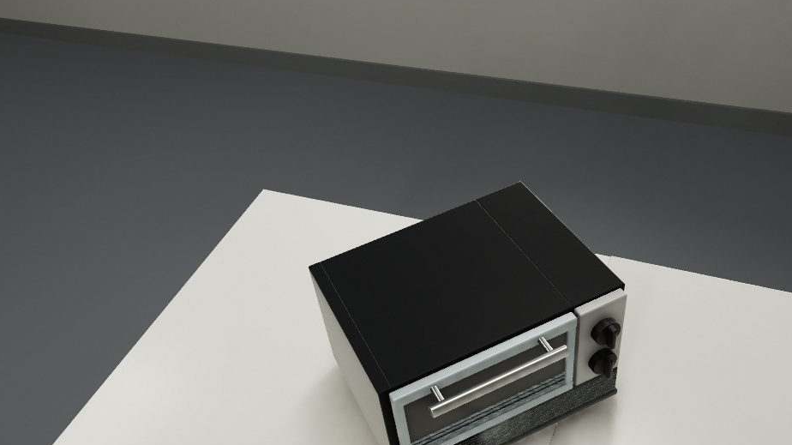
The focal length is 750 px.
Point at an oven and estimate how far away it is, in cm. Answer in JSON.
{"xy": [505, 324], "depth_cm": 78.5}
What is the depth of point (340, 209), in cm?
125.7
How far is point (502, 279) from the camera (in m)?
0.832
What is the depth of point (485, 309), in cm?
80.3
